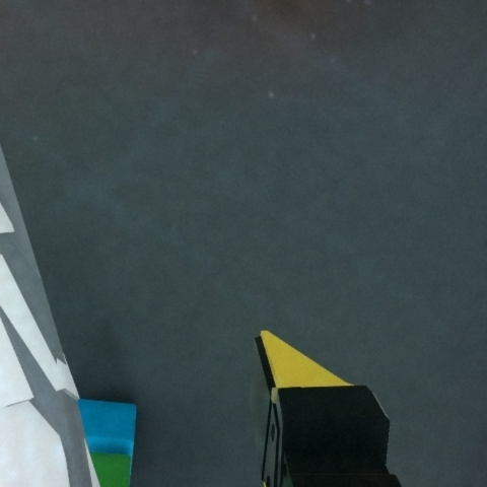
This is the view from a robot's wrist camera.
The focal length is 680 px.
**is it lined up with the spot at x=380, y=373 within 5 cm or not
Answer yes or no.**
No

**Give me the side offset to the spot at x=355, y=105, measured from the fingertips. Tell me briefly.**
Roughly 7.4 cm to the right.

**You're trying to reach the spot at x=469, y=175. Move left or right? Tell me briefly.**
Right, I think.

**What is the forward (approach-axis) distance from the jaw tips to the spot at x=380, y=373? Tell me briefly.**
About 8.7 cm, forward only.

**What's the depth to the spot at x=355, y=105? Tell me briefly.**
24.5 cm from the camera.

